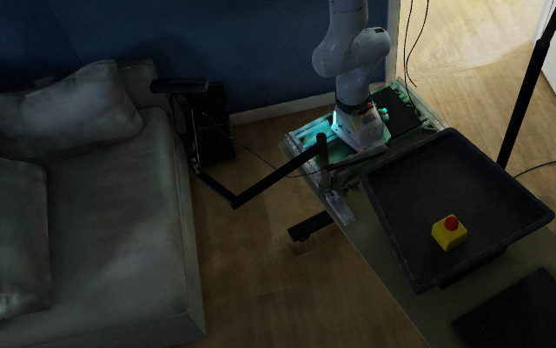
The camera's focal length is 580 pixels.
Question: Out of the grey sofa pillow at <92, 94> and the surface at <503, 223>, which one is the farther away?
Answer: The grey sofa pillow at <92, 94>

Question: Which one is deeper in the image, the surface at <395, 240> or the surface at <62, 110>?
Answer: The surface at <62, 110>

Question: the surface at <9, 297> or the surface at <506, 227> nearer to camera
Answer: The surface at <506, 227>

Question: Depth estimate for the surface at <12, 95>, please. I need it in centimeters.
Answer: Roughly 246cm

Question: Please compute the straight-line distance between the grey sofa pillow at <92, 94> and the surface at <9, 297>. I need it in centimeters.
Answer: Roughly 86cm

